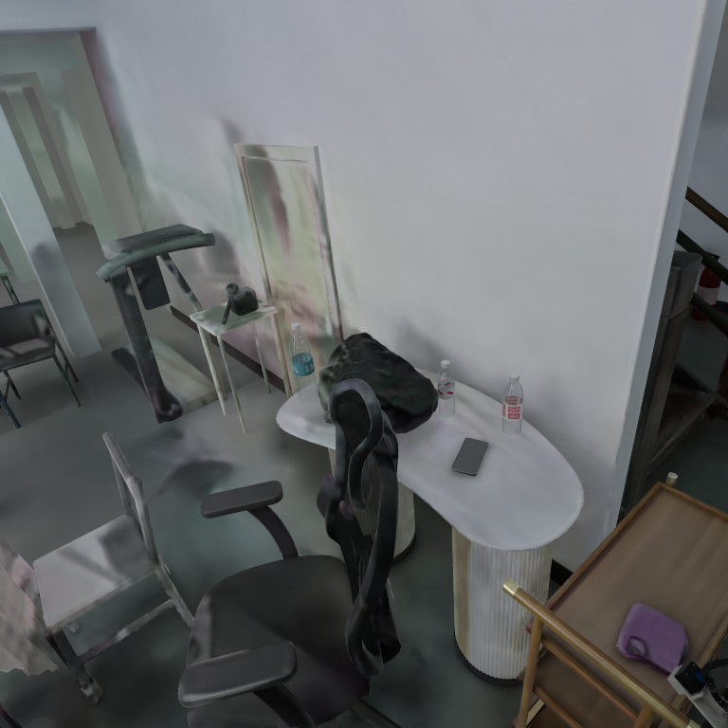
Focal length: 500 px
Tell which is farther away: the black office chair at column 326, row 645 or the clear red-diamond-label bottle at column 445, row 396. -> The clear red-diamond-label bottle.
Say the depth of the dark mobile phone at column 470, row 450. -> Around 1.55 meters.
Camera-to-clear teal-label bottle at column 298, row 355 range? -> The clear teal-label bottle at column 298, row 355 sits about 1.79 meters away.
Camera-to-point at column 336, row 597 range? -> It's about 1.52 meters away.
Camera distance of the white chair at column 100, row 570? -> About 1.74 meters.
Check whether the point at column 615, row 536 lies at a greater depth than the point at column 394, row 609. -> no
